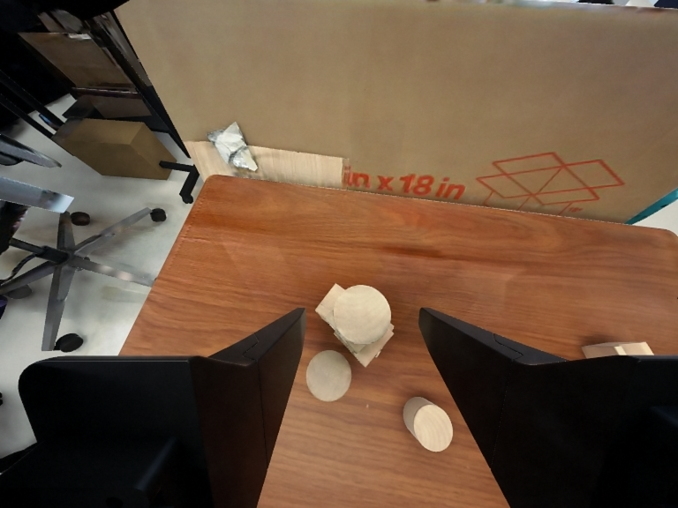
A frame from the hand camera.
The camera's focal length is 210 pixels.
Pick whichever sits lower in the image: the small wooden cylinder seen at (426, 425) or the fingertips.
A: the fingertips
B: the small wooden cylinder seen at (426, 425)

B: the small wooden cylinder seen at (426, 425)

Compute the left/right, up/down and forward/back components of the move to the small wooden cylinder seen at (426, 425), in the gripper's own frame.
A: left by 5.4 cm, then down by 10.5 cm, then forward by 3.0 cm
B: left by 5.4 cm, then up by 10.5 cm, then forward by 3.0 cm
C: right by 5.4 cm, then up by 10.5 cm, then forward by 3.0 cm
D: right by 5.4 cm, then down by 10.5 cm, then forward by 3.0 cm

D: right by 5.4 cm, then down by 10.5 cm, then forward by 3.0 cm

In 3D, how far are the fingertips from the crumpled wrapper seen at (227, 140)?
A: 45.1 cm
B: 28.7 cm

B: 28.7 cm

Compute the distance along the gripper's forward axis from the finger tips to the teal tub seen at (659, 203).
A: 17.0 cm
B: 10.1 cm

A: 17.0 cm

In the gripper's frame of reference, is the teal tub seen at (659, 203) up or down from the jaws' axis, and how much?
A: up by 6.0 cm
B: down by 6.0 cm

A: up by 6.0 cm

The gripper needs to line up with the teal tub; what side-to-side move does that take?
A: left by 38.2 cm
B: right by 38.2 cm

B: right by 38.2 cm

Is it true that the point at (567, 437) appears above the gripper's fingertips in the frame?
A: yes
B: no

B: no

